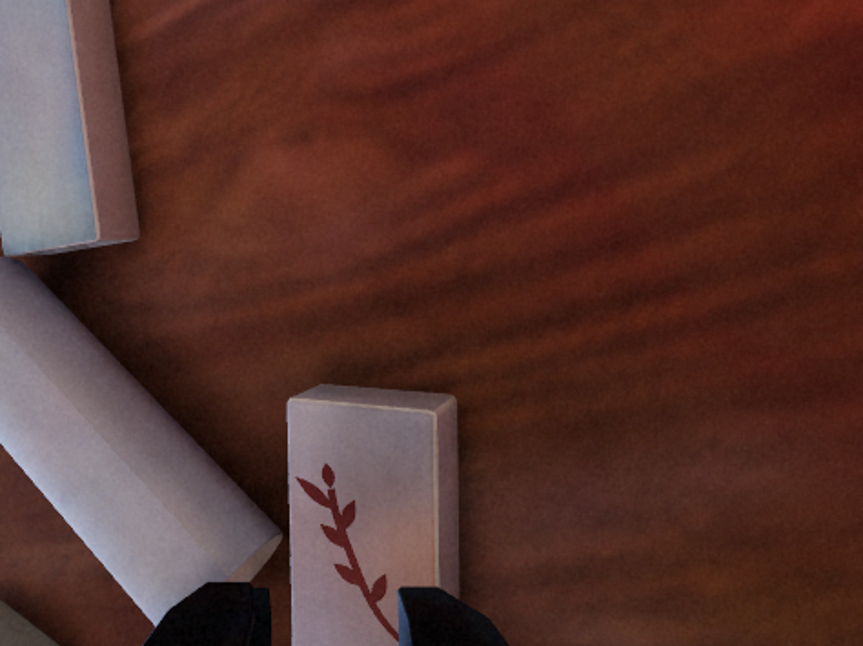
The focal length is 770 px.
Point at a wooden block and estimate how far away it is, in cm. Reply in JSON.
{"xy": [377, 499], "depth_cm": 14.0}
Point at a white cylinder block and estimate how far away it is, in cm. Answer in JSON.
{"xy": [81, 455], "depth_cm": 15.3}
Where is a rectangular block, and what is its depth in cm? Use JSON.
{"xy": [33, 50], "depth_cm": 17.1}
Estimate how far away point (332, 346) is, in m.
0.159
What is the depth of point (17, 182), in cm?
17.5
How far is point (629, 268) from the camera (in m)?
0.134
